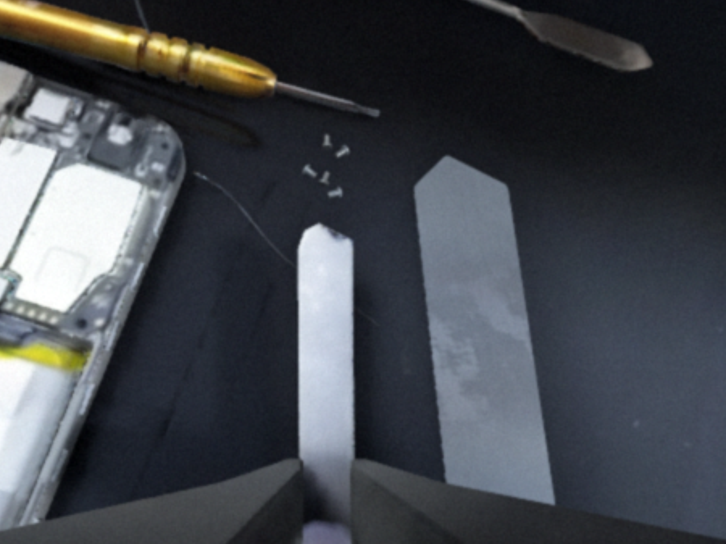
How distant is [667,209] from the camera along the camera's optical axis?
0.459ft

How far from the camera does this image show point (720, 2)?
160mm

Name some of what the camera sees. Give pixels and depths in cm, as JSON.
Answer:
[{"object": "metal spatula", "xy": [626, 55], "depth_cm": 14.8}, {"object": "gold screwdriver", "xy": [134, 49], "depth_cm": 12.0}]

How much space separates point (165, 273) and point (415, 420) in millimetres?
55

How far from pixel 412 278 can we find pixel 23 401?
7.3 centimetres

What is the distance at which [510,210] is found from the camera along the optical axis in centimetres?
13.2

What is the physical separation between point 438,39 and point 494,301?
60 millimetres

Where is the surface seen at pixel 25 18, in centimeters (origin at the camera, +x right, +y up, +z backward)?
(-6.4, 4.8, -11.6)

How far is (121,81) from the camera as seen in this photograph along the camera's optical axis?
0.125 meters

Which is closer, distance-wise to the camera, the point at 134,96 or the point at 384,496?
the point at 384,496

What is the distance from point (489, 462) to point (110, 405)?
70mm

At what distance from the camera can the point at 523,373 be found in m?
0.122

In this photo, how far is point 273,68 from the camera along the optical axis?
0.433ft

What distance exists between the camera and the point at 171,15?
13.1cm

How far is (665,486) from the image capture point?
12.1cm

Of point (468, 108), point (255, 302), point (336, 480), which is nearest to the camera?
point (336, 480)

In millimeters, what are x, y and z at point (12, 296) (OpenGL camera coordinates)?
(-60, -4, -102)

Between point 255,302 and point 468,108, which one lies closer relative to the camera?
point 255,302
